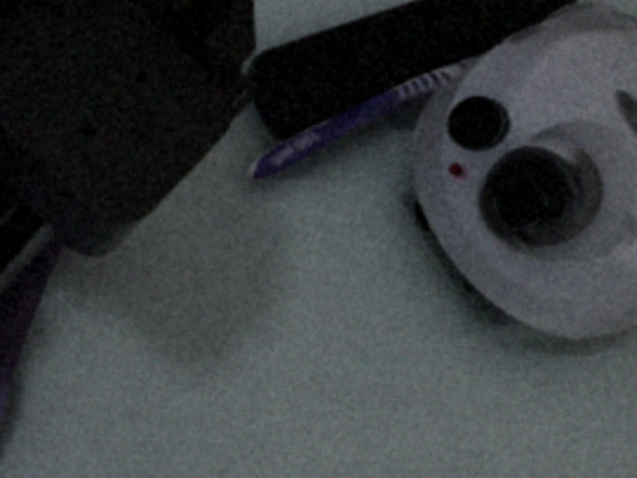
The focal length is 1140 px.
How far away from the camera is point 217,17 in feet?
0.934

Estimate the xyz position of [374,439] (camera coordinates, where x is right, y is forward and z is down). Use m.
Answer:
(0.023, 0.481, 0.082)

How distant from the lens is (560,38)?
0.496 metres

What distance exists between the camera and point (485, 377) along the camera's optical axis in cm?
51.3

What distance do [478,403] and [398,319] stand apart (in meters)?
0.049

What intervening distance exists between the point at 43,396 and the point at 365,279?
0.153 m

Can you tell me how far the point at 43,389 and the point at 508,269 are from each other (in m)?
0.192

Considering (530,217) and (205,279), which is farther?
(205,279)

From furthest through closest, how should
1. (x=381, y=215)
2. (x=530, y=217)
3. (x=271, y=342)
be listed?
1. (x=381, y=215)
2. (x=271, y=342)
3. (x=530, y=217)

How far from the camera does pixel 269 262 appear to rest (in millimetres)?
496

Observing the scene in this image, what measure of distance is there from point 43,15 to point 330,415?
10.07 inches

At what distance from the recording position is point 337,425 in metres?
0.478

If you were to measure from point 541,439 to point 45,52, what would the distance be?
1.055 ft

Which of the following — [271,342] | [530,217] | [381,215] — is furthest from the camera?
[381,215]

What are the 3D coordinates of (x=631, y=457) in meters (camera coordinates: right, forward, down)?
(0.137, 0.524, 0.096)

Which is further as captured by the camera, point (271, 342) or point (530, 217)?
point (271, 342)

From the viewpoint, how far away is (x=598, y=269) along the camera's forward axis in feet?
1.542

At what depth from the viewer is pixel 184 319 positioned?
1.545 feet

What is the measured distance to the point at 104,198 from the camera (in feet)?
0.854

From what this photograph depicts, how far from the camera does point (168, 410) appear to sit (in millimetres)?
453

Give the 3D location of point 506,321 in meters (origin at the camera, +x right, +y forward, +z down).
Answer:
(0.081, 0.505, 0.035)

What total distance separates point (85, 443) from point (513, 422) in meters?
0.188
